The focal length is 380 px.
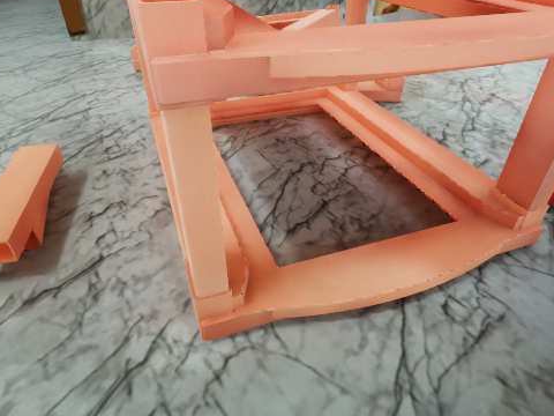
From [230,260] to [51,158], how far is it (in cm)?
23.2

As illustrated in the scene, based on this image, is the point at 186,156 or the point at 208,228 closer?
the point at 186,156

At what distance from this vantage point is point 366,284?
0.264 metres

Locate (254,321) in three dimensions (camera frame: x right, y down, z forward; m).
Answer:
(-0.015, 0.076, 0.252)

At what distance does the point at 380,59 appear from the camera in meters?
0.161

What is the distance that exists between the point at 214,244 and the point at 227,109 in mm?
344

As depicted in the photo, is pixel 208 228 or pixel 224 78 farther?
pixel 208 228

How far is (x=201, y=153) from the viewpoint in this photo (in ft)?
0.582

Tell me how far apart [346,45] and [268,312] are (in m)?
0.169

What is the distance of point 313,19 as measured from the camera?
0.703m

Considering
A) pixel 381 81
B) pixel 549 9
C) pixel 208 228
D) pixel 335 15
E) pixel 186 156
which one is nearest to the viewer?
pixel 186 156

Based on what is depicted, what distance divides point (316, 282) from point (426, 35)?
0.539 ft

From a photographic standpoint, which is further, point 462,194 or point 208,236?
point 462,194

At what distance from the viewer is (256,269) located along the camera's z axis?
0.275 metres

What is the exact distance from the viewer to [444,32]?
0.592ft

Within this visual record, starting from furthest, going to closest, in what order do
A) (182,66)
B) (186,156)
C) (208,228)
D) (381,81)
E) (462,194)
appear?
(381,81) > (462,194) > (208,228) > (186,156) > (182,66)

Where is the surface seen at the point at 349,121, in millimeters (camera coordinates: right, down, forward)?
(92, -110, 486)

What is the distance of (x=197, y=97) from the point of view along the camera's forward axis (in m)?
0.156

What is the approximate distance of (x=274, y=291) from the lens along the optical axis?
258 mm

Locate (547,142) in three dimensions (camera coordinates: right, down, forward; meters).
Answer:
(0.199, -0.048, 0.280)

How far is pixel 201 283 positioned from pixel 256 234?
0.091 m

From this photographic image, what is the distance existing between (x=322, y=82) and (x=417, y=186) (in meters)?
0.228

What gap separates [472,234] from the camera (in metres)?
0.308
